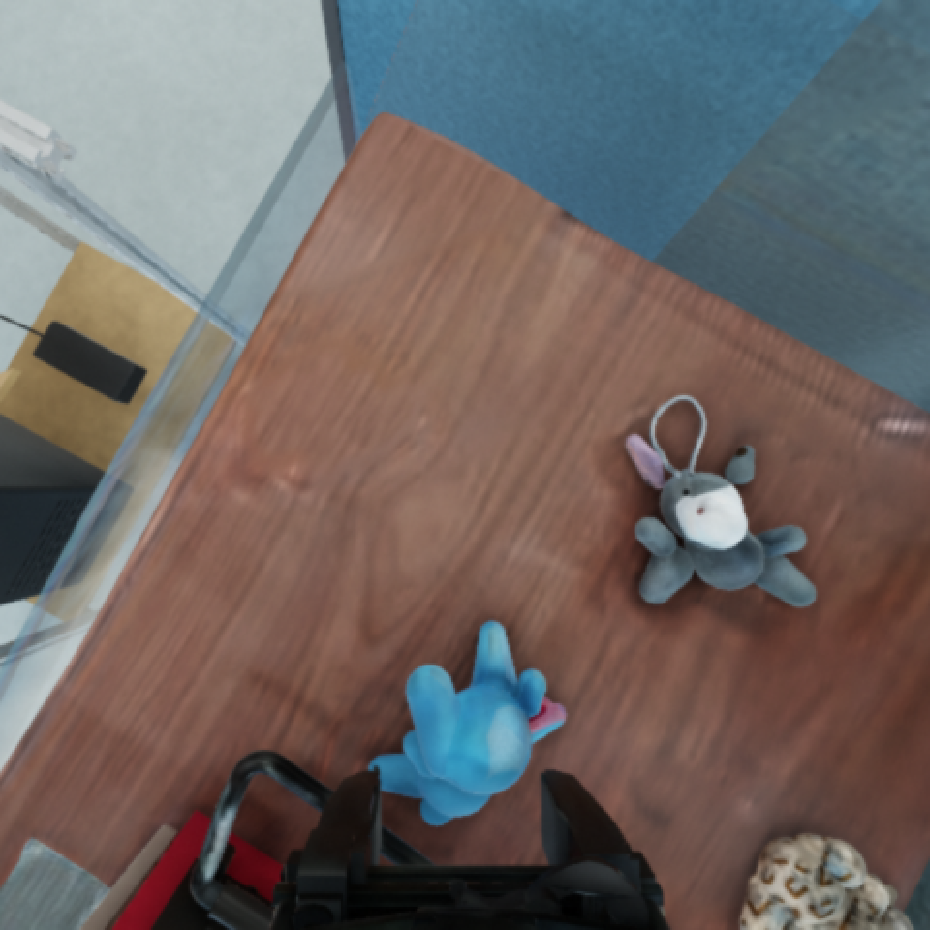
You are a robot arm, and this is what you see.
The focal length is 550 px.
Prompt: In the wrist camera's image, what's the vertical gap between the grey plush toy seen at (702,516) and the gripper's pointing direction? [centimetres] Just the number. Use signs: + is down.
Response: -9.6

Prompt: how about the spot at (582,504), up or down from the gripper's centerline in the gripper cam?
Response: up

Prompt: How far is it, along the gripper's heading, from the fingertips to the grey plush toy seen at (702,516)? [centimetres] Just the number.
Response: 2.7

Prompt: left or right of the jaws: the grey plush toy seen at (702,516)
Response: right

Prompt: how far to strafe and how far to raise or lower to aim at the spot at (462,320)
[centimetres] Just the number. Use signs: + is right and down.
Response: (0.4, -18.8)

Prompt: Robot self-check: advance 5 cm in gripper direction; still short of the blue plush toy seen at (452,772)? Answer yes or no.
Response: No.

